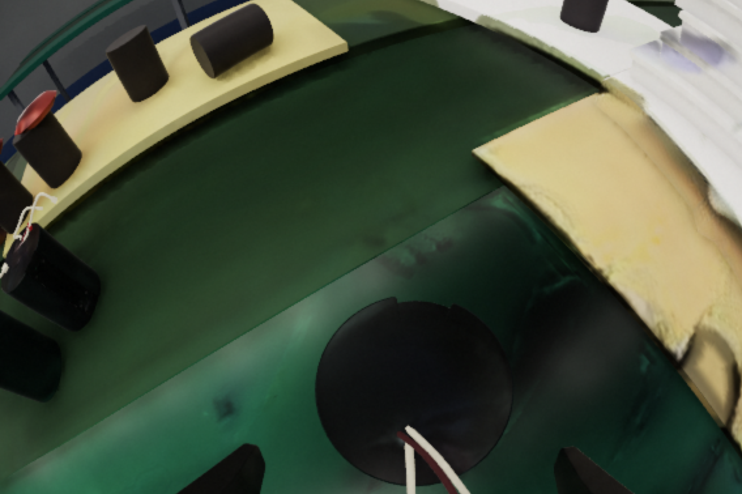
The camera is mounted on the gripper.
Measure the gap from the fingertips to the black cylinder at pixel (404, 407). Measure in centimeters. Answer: About 3.5 centimeters.
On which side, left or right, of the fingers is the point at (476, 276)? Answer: Right.
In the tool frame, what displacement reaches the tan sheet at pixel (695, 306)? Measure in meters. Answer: Right 0.241 meters, down 0.030 meters and forward 0.144 meters.
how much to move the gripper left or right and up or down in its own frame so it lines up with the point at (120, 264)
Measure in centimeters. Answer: Left 31.6 centimeters and down 1.2 centimeters.
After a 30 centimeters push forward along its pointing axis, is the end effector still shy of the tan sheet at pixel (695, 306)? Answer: No.
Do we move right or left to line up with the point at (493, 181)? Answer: Right.
